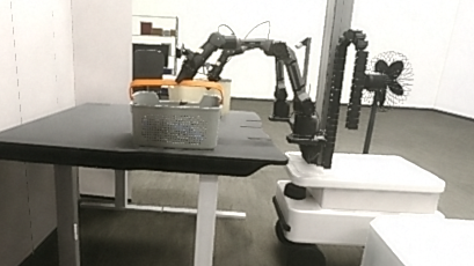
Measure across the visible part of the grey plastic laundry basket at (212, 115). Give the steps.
Real span ~ 34.8 cm
Edge pixels: (131, 113), (220, 116)
Apparent span = sqrt((220 - 131)**2 + (116 - 113)**2) = 89 px
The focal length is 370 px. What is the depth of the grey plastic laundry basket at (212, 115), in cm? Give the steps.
Distance from the camera = focal length * real span / apparent span = 370 * 34.8 / 89 = 144.7 cm
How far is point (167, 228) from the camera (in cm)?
243.4
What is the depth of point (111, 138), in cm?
159.8
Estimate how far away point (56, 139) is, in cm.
152.9
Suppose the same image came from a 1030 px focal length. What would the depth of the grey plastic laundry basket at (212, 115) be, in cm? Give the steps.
Distance from the camera = focal length * real span / apparent span = 1030 * 34.8 / 89 = 402.7 cm
